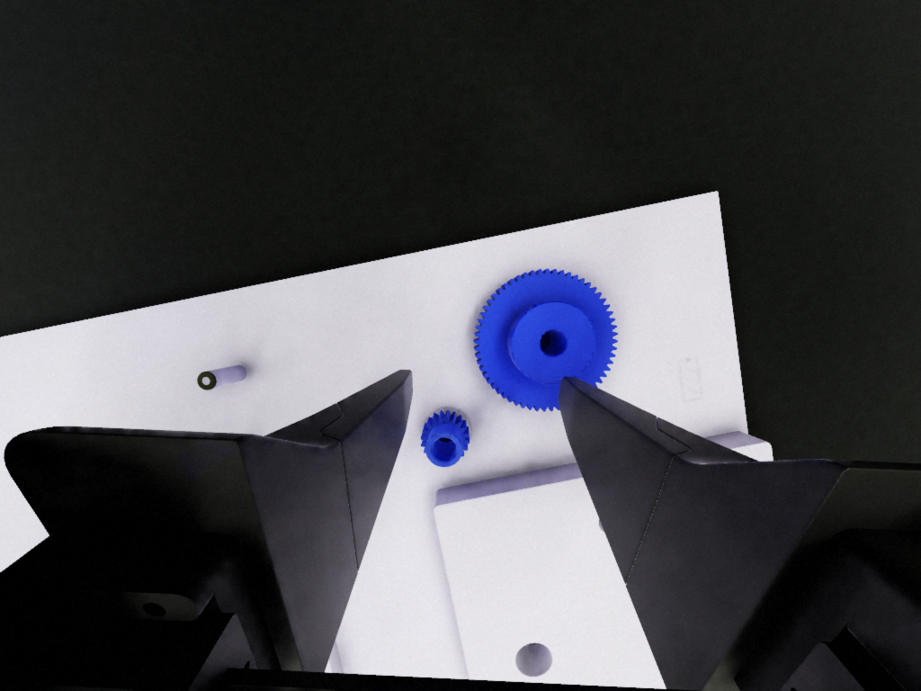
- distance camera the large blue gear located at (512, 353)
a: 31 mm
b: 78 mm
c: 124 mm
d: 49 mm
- c
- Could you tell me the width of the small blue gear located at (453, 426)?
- 22 mm
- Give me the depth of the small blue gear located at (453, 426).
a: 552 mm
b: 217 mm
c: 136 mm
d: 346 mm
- c
